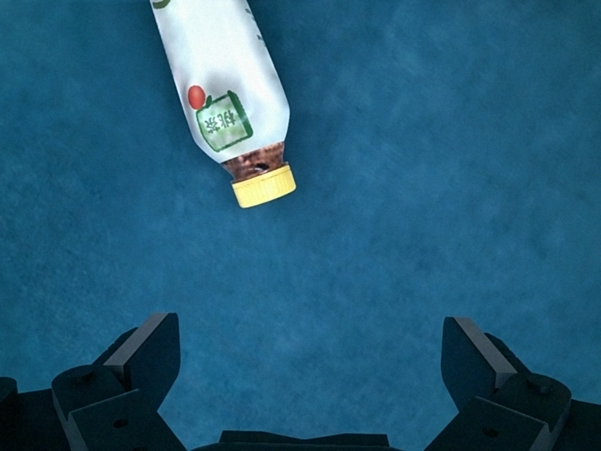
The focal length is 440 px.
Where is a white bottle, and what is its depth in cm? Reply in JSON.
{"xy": [199, 59], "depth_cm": 25.7}
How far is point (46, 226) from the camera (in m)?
0.34
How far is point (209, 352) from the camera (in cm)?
36.0
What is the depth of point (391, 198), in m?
0.34
